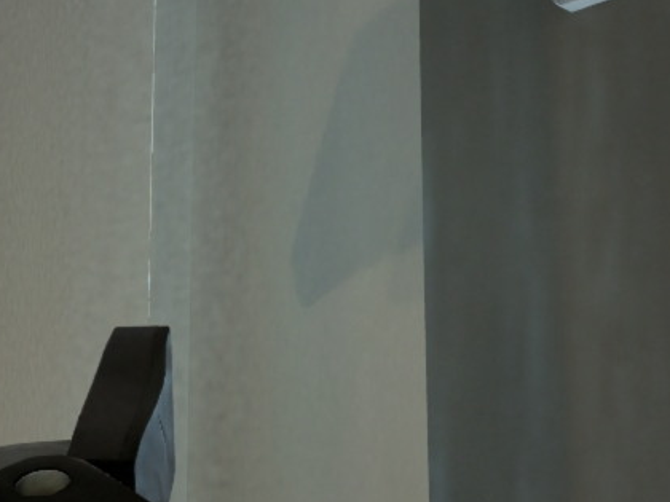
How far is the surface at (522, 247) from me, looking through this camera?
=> Approx. 28.1 centimeters.
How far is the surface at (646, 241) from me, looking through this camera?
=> Approx. 25.9 centimeters.
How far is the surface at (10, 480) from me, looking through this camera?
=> Approx. 10.9 centimeters.
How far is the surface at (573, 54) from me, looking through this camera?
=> Approx. 28.1 centimeters.
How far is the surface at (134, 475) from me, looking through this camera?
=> Approx. 11.8 centimeters.
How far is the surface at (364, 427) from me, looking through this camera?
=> Approx. 15.7 centimeters.
